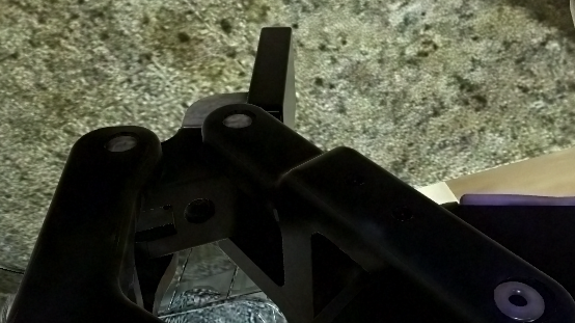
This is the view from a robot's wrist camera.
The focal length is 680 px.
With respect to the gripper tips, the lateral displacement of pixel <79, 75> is 9.6 in to the left.
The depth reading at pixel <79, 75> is 21.5 in.
